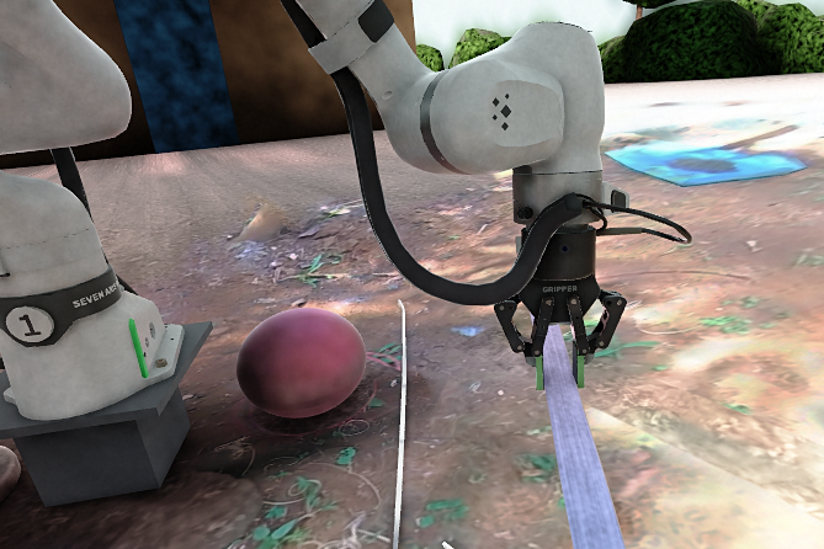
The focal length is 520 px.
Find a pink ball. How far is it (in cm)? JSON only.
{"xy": [293, 361], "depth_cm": 73.7}
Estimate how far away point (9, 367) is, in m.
0.58
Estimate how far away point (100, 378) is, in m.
0.59
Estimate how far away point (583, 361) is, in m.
0.55
